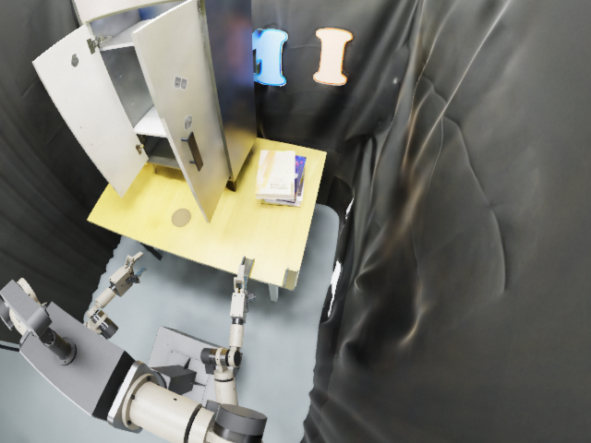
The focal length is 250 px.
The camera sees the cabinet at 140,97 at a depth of 915 mm.
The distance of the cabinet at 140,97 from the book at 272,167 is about 714 mm.
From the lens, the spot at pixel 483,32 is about 374 mm away.
